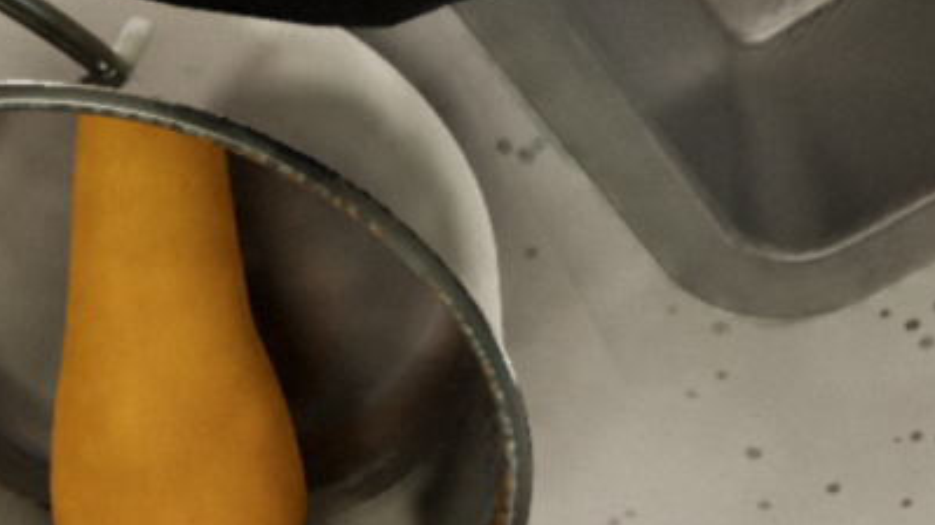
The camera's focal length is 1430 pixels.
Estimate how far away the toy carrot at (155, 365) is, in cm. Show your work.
Physical span ≈ 3.5 cm
Endpoints: (61, 365), (271, 365)
Span in the image = 271 − 61 = 210 px
Distance = focal length × physical span / span in the image = 1430 × 3.5 / 210 = 23.8 cm
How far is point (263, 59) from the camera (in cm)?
20.5
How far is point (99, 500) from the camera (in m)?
0.24
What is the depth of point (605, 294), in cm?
26.8
